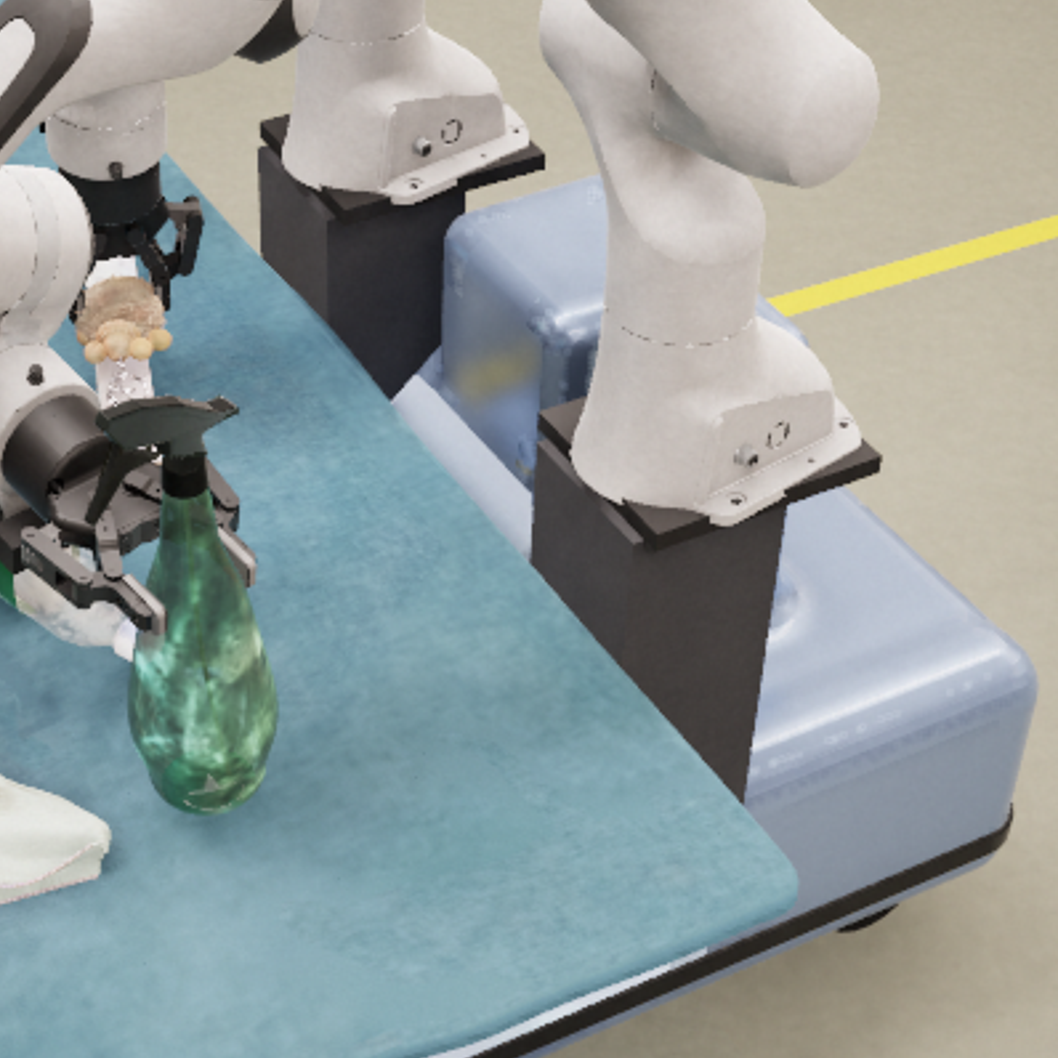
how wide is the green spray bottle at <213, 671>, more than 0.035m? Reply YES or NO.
YES
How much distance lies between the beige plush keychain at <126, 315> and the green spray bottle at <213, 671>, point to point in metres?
around 0.48m
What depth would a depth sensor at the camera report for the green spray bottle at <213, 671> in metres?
around 1.51m
